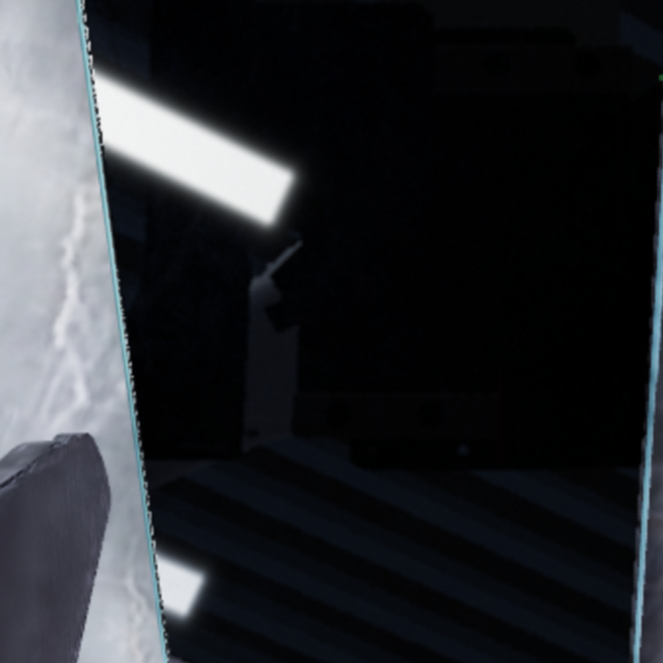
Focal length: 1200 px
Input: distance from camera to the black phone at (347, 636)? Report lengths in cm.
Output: 17.3 cm.
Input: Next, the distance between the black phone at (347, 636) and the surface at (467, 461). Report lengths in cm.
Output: 3.4 cm.
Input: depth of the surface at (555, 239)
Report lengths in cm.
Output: 14.9 cm.
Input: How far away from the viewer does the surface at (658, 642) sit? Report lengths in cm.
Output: 18.0 cm.
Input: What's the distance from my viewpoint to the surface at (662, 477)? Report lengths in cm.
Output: 17.1 cm.
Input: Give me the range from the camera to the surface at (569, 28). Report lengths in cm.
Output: 14.1 cm.
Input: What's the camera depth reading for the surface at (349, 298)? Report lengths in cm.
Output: 15.5 cm.
